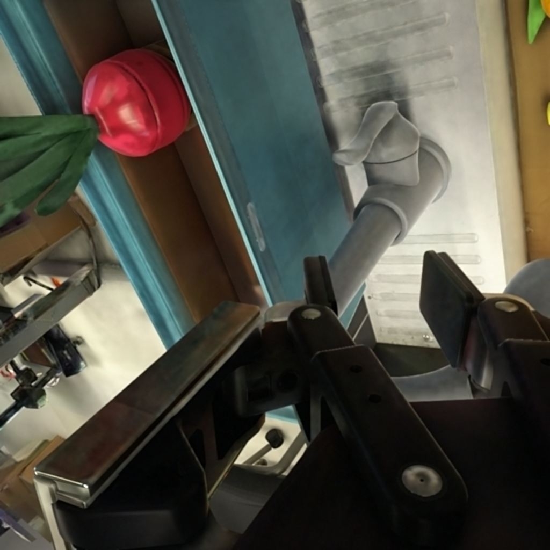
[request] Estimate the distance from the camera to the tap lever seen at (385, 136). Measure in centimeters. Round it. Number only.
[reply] 29
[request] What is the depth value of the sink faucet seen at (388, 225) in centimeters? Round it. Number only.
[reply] 29
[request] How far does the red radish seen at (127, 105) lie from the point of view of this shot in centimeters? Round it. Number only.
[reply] 23
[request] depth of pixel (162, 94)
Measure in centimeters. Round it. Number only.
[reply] 24
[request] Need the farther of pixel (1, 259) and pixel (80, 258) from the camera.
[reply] pixel (80, 258)
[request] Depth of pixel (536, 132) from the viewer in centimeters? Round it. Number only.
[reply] 40
